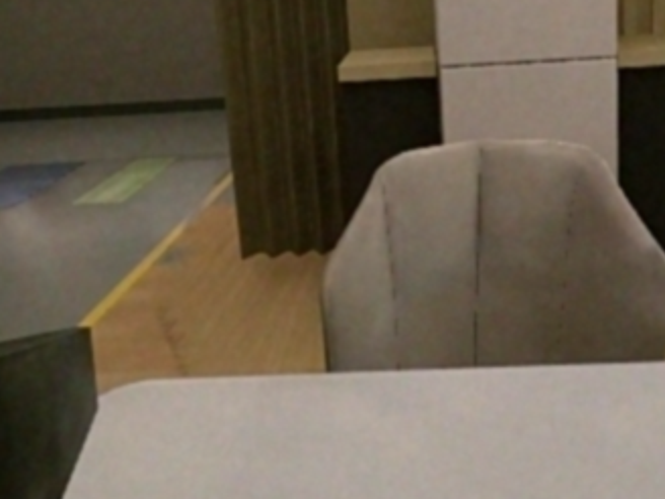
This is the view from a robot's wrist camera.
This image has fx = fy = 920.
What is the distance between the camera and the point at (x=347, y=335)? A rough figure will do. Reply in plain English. About 107 cm.
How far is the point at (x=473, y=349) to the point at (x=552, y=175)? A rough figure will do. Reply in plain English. About 25 cm apart.
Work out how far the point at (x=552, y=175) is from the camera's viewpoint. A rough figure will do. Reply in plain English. I'd estimate 115 cm.
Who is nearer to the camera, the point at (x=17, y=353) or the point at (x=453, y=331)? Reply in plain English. The point at (x=17, y=353) is closer.
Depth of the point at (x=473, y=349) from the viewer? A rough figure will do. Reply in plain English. 121 cm from the camera.
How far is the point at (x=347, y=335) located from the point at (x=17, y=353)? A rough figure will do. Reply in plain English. About 98 cm apart.
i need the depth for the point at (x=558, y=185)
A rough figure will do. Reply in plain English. I'd say 114 cm.
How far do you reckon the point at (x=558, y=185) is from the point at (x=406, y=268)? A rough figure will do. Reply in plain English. 22 cm
